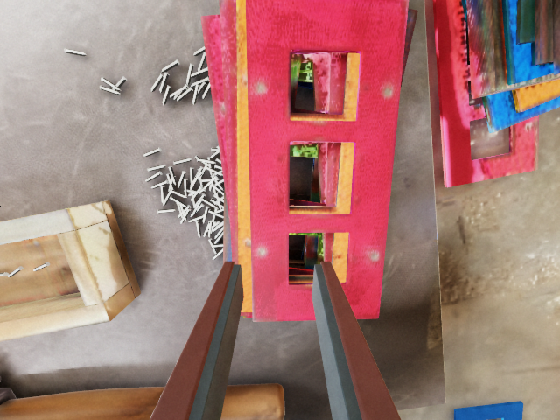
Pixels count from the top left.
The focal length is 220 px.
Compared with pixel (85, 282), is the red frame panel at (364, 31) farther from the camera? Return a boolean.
False
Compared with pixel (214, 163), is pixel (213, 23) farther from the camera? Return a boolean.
False
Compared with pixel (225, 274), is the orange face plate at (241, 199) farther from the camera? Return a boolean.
True
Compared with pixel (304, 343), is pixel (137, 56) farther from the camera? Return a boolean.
False
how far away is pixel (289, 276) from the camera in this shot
142 mm
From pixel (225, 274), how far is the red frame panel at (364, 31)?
137 mm
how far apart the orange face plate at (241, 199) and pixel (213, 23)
95 mm
